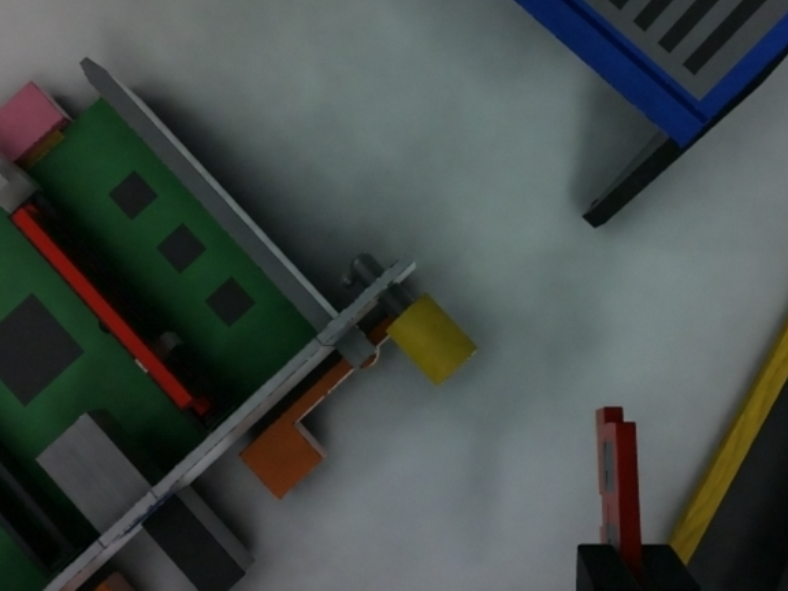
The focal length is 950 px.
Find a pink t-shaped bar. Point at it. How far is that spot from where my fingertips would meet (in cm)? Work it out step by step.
Where the fingertips would meet: pixel (619, 580), depth ≈ 18.9 cm
Pink t-shaped bar: pixel (14, 118), depth ≈ 26.0 cm
Forward = object depth - fingertip depth = 26.0 - 18.9 = 7.1 cm
Right of the fingertips ≈ -14.9 cm
Down from the fingertips ≈ -10.3 cm
Distance = √(forward² + right² + down²) = √(7.1² + (-14.9)² + (-10.3)²) = 19.5 cm
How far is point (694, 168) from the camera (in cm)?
26.8
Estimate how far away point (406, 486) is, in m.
0.264
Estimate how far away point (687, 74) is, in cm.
17.4
